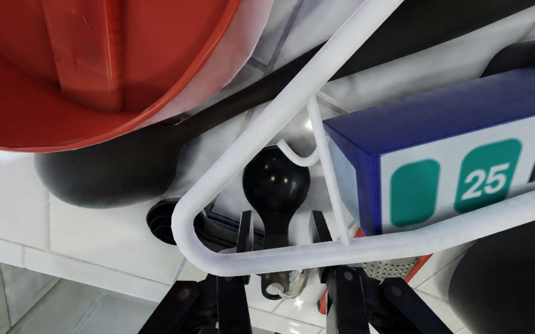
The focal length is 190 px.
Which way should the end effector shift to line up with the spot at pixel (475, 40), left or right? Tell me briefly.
Easy: right.
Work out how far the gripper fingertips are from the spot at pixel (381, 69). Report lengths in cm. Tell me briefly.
Estimated at 10.8 cm.
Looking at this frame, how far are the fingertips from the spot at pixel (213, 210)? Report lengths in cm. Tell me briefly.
It measures 5.4 cm.
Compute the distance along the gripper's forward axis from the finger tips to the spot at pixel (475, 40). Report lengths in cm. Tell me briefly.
Around 2.8 cm forward.
